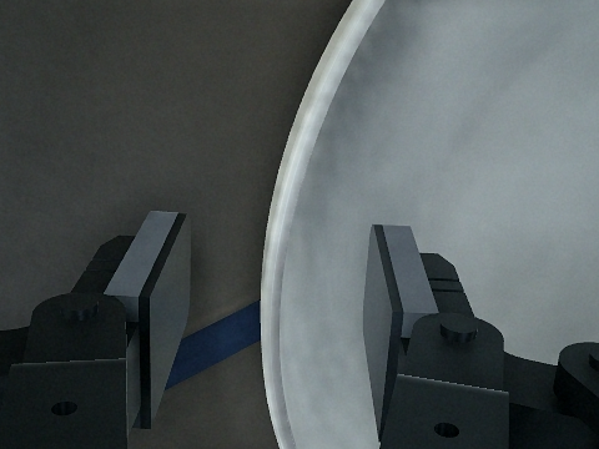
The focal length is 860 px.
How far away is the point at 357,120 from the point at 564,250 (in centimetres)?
7.7

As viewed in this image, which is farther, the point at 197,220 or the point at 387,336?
the point at 197,220

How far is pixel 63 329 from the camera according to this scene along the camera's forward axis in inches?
4.30

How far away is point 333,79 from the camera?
5.54 inches

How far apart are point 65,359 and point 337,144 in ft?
0.289

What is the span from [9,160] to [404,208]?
0.278 ft

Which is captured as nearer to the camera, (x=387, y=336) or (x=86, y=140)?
(x=387, y=336)

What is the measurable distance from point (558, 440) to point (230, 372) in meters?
0.099

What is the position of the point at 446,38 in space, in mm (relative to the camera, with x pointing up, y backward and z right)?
(39, -180, 31)

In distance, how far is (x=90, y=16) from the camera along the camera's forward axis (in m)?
0.151

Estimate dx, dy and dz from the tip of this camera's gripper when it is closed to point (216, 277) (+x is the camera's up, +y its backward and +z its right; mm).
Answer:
(-1, -29, -14)

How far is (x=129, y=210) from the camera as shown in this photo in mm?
168

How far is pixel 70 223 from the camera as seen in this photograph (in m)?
0.164

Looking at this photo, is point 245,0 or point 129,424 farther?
point 245,0

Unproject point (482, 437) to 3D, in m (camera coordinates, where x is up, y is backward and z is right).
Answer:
(-0.021, -0.084, 0.018)

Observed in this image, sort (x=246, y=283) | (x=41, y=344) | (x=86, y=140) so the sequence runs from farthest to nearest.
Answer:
(x=246, y=283), (x=86, y=140), (x=41, y=344)

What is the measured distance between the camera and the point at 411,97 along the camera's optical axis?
18.2 cm

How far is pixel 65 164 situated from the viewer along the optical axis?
15.9 cm

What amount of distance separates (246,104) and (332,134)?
0.018m

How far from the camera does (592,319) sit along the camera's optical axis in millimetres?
237

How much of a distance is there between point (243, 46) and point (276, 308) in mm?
52

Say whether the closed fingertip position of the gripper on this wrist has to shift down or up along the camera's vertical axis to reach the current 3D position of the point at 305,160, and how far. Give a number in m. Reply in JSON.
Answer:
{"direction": "up", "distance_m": 0.021}

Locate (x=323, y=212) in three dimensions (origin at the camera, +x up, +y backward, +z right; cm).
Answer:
(0.3, -18.1, 0.5)

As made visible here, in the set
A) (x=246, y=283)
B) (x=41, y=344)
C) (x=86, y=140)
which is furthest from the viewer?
(x=246, y=283)

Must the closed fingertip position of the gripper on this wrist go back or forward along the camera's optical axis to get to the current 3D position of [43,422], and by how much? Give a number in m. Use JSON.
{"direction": "back", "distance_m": 0.071}

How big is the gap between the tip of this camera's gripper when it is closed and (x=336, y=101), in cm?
4.0

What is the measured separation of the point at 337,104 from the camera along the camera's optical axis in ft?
0.561
